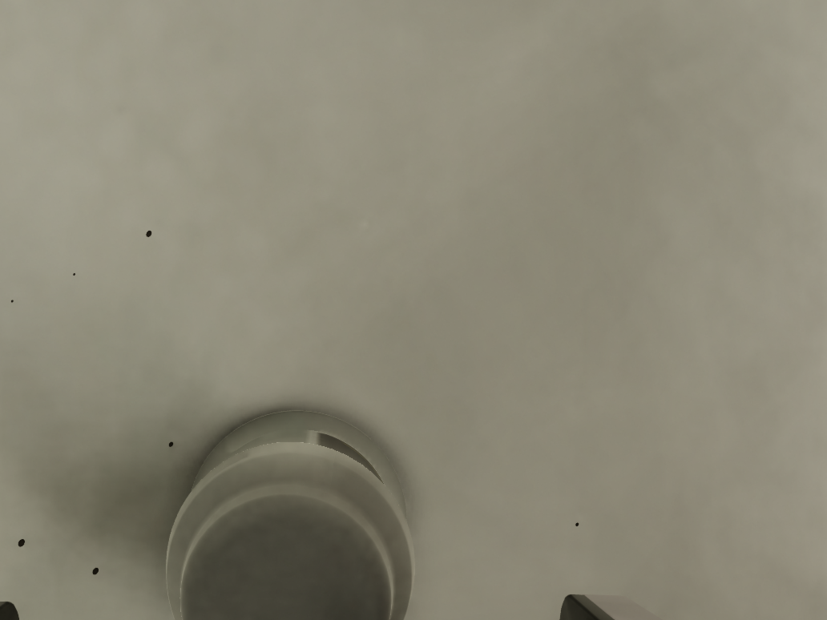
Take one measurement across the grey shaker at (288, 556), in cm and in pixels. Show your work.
True size ≈ 3.7 cm
Opposite edges: (182, 503), (405, 615)
Apparent size = √((405 − 182)² + (615 − 503)²) = 250 px
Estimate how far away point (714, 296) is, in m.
0.198
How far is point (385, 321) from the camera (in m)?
0.198
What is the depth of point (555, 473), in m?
0.198
